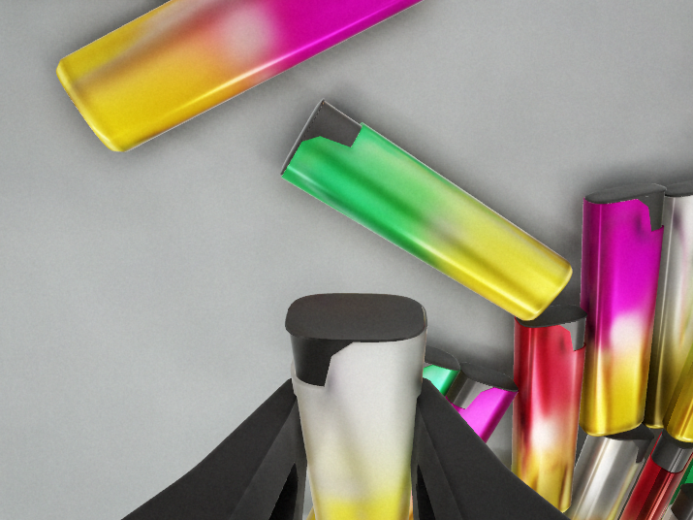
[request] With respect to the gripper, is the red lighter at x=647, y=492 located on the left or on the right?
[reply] right
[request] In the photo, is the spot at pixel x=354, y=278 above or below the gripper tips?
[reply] above
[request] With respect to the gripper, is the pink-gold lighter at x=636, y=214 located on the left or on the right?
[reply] right
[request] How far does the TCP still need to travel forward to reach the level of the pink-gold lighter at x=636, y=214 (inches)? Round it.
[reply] 2
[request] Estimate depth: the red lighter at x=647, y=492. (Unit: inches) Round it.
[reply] 6
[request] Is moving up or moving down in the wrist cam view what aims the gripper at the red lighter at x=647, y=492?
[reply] down
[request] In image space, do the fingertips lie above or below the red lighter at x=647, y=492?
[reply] above
